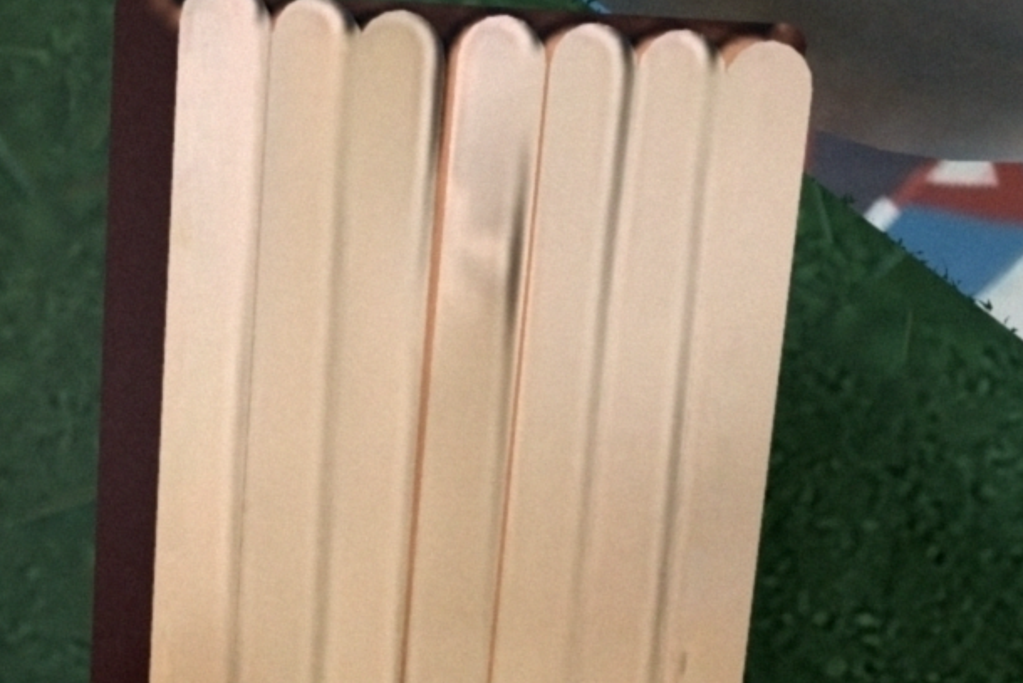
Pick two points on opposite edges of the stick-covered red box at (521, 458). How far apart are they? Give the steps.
Physical span ~ 7.3 cm
Endpoints: (99, 443), (767, 467)
Span in pixels = sqrt((767 - 99)**2 + (467 - 443)**2) = 668 px
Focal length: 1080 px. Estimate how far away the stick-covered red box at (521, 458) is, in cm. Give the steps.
Depth = focal length * physical span / span in pixels = 1080 * 7.3 / 668 = 11.8 cm
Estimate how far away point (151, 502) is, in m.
0.120
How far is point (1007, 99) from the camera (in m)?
0.262
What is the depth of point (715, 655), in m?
0.120
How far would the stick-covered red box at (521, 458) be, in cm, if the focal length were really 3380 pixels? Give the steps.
Depth = focal length * physical span / span in pixels = 3380 * 7.3 / 668 = 36.9 cm
